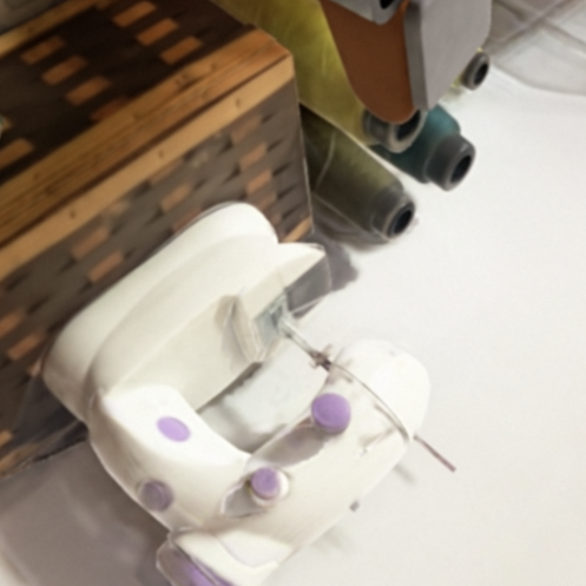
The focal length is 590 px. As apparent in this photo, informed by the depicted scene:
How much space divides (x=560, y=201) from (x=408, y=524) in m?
0.367

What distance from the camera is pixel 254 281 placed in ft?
1.319

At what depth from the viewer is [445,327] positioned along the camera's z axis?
1.683 feet

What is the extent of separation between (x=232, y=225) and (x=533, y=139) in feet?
1.258

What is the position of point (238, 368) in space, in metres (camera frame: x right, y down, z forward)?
(-0.039, 0.060, 0.456)

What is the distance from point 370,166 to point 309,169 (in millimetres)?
52

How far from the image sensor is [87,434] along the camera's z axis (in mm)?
484

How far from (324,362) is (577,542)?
23.6cm

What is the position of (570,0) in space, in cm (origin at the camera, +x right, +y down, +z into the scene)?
(35.1, -35.9, 77.0)

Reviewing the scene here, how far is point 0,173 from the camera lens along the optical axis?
37.0 cm

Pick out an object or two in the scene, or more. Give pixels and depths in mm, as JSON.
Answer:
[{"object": "white mini sewing machine", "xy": [225, 537], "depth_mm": 322}]

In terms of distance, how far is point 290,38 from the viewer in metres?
0.449

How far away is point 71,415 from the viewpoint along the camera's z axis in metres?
0.460

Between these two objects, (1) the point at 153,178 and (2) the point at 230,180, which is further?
(2) the point at 230,180

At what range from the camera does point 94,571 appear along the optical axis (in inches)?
16.57

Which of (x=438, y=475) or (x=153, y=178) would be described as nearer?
(x=153, y=178)

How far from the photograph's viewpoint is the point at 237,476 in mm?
338
